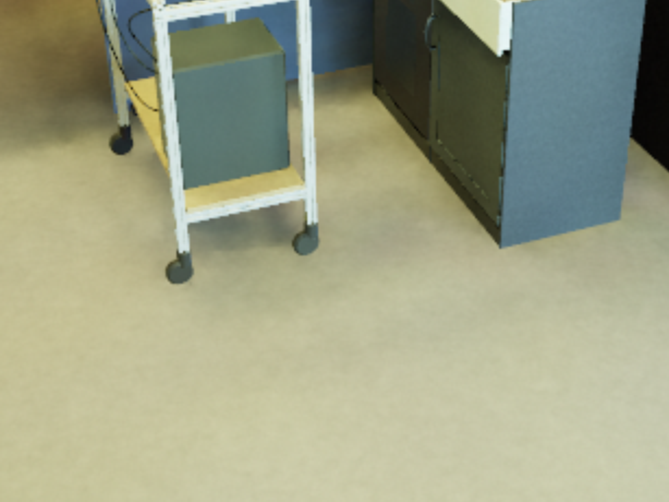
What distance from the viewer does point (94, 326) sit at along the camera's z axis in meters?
2.481

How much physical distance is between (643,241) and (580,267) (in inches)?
6.48

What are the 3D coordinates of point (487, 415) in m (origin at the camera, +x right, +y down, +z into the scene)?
(0.260, 0.280, 2.262)

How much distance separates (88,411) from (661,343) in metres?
1.031

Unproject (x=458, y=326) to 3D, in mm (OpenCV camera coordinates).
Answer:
(231, 139, 2459)

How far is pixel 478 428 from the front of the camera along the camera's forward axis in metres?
2.237

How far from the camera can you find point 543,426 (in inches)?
88.10

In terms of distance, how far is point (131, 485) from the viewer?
2.148 metres

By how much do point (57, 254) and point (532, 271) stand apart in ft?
3.123

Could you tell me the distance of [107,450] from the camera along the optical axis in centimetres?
221.4

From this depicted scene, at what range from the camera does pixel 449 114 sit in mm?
2747

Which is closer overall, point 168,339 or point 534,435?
point 534,435

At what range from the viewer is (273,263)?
2.632m

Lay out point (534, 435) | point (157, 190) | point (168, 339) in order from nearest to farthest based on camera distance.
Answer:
point (534, 435) < point (168, 339) < point (157, 190)

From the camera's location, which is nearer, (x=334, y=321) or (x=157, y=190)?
(x=334, y=321)

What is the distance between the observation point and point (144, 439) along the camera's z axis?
87.90 inches

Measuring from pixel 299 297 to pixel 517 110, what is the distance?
1.794 ft

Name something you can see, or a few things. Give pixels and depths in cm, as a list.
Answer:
- sink cabinet door (460, 88): 266.0 cm
